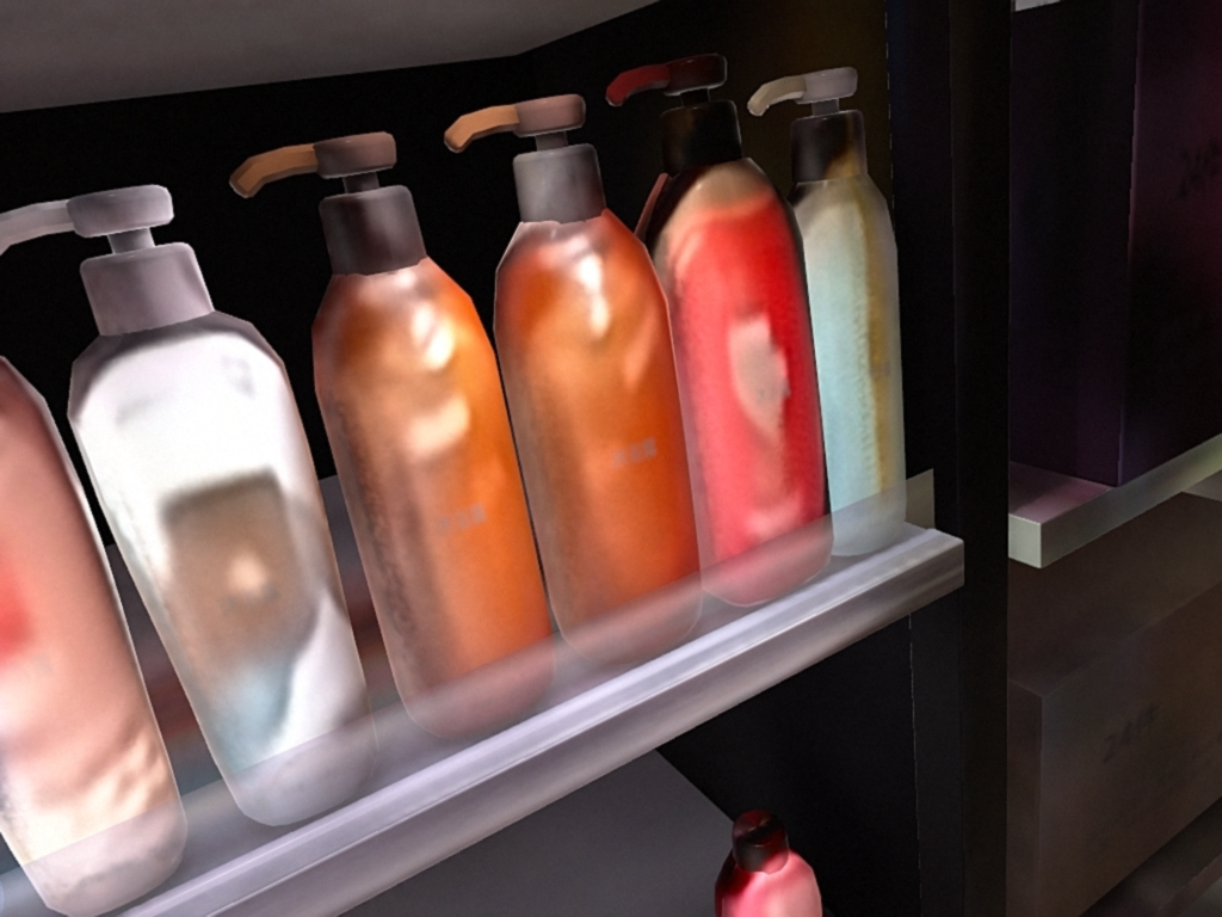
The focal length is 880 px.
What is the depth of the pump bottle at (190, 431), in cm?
28.4
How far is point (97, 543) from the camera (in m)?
0.281
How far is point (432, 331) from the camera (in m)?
0.306
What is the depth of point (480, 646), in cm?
34.1
